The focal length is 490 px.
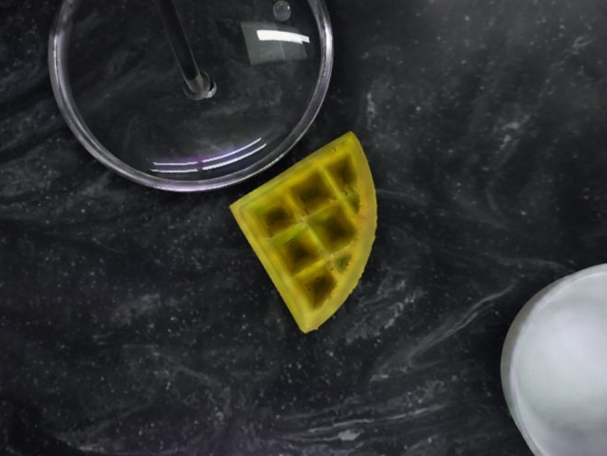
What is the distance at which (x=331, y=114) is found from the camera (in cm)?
29.9

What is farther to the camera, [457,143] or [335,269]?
[457,143]

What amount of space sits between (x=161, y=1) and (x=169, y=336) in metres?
0.181

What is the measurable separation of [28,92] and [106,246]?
107 mm

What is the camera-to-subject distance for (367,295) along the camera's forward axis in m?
0.291

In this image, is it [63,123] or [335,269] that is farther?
[63,123]

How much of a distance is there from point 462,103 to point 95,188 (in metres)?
0.228

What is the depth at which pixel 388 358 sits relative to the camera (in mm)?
287

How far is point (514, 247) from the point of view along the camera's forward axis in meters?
0.290

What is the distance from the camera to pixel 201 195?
0.298m

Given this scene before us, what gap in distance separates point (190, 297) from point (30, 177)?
122 millimetres

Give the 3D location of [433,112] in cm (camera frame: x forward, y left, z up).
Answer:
(29.7, -7.9, 7.0)

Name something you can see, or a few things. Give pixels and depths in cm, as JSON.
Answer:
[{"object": "yellow wedge", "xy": [309, 214], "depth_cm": 26.0}]

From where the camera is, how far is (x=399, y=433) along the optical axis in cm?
28.4

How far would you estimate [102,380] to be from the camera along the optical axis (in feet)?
0.957

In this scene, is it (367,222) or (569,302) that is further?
(569,302)

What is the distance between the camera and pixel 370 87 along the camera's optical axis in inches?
11.79

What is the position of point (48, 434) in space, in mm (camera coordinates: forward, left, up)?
(290, 151, -122)
